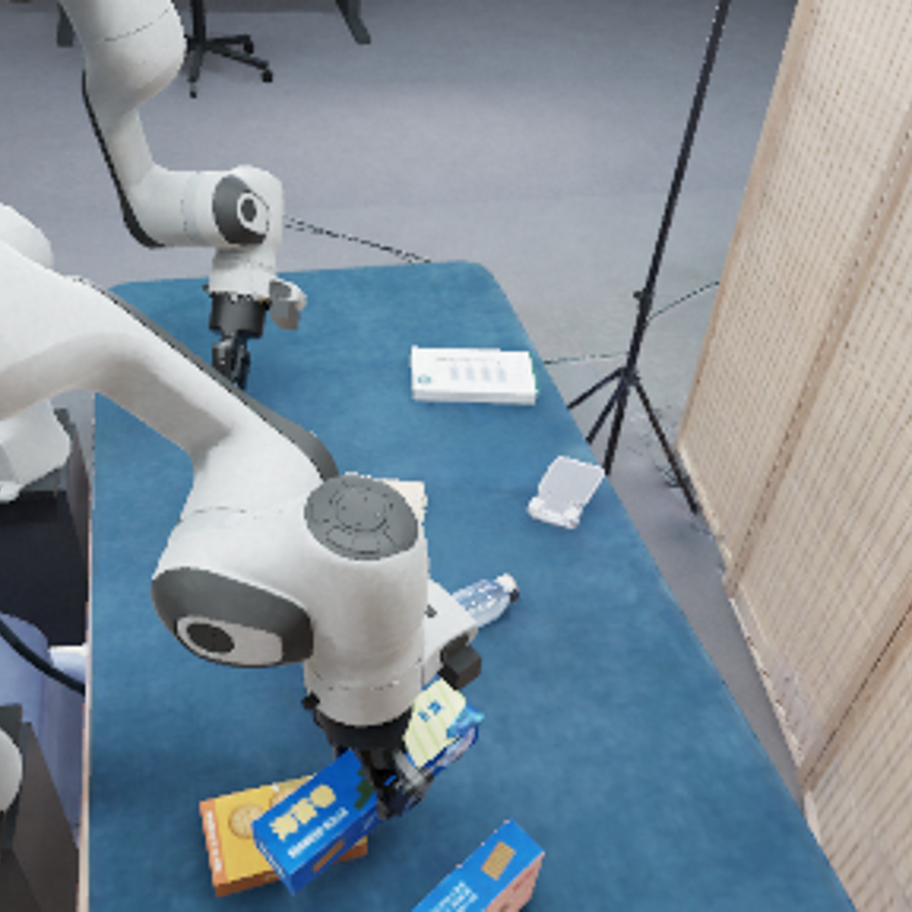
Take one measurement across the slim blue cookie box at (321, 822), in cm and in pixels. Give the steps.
Real span ≈ 6.5 cm
Endpoints: (296, 788), (344, 852)
Span in the image = √((344 - 296)² + (852 - 788)²) = 80 px
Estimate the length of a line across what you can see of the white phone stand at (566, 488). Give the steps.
Real span ≈ 9.3 cm
Endpoints: (548, 522), (582, 462)
Span in the image = √((582 - 548)² + (522 - 462)²) = 69 px
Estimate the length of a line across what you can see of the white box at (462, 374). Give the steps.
Real span ≈ 19.9 cm
Endpoints: (412, 373), (538, 378)
Span in the image = √((538 - 412)² + (378 - 373)²) = 126 px
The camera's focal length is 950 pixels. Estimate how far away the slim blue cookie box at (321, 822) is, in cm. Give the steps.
Depth = focal length × real span / span in the image = 950 × 6.5 / 80 = 77.2 cm
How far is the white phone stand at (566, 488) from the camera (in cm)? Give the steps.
Depth = focal length × real span / span in the image = 950 × 9.3 / 69 = 128.0 cm
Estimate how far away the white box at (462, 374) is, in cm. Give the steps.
Depth = focal length × real span / span in the image = 950 × 19.9 / 126 = 150.0 cm
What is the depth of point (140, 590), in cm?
115.7
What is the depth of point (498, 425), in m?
1.444
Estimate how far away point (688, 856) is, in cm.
95.9
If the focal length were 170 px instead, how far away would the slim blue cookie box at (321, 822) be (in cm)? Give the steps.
Depth = focal length × real span / span in the image = 170 × 6.5 / 80 = 13.8 cm
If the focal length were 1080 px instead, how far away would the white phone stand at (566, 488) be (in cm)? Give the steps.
Depth = focal length × real span / span in the image = 1080 × 9.3 / 69 = 145.6 cm
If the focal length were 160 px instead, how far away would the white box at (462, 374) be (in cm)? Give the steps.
Depth = focal length × real span / span in the image = 160 × 19.9 / 126 = 25.3 cm
